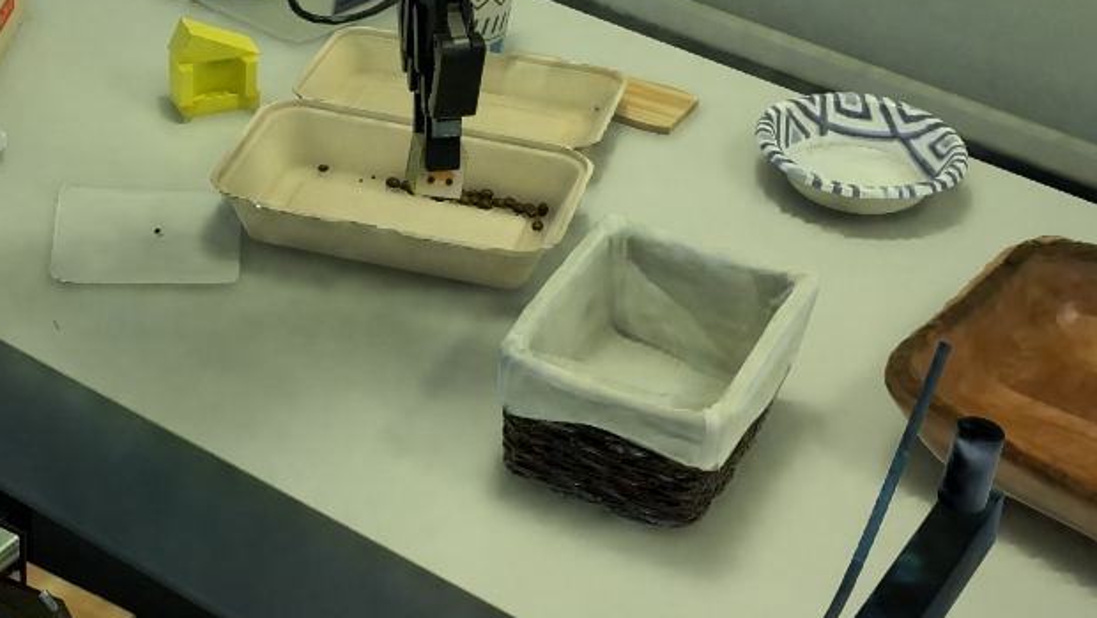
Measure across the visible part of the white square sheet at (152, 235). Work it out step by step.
True span ≈ 12.6 cm
Opposite edges: (53, 233), (240, 238)
Span in pixels = √((240 − 53)² + (238 − 233)²) = 187 px
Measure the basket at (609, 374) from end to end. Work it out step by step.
True span ≈ 15.9 cm
Opposite edges: (516, 320), (769, 413)
Span in pixels = √((769 − 516)² + (413 − 320)²) = 270 px
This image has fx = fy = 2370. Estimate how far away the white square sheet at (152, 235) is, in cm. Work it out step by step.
Distance from the camera = focal length × true span / span in pixels = 2370 × 12.6 / 187 = 159.7 cm
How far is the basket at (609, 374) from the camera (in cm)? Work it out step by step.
Distance from the camera = focal length × true span / span in pixels = 2370 × 15.9 / 270 = 139.6 cm
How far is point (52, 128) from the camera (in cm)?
172.8
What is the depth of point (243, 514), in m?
1.400
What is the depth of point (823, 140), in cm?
175.7
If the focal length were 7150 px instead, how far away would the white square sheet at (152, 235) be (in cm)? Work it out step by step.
Distance from the camera = focal length × true span / span in pixels = 7150 × 12.6 / 187 = 481.8 cm
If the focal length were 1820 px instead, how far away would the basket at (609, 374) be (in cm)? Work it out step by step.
Distance from the camera = focal length × true span / span in pixels = 1820 × 15.9 / 270 = 107.2 cm
